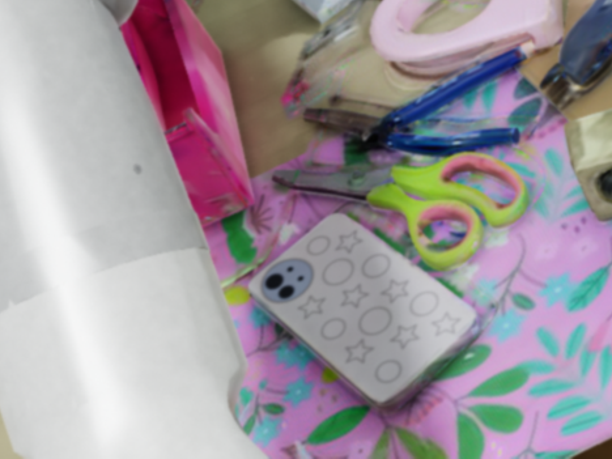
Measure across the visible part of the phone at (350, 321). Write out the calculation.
Physical span ≈ 8.4 cm
Endpoints: (319, 358), (406, 258)
Apparent span = sqrt((406 - 319)^2 + (358 - 258)^2) = 133 px
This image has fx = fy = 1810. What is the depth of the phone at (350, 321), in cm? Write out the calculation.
Depth = focal length * physical span / apparent span = 1810 * 8.4 / 133 = 114.3 cm
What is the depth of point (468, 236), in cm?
111.7
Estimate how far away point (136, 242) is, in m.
0.646
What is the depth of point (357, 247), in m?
1.147
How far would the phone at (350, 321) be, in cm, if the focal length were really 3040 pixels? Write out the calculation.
Depth = focal length * physical span / apparent span = 3040 * 8.4 / 133 = 192.0 cm
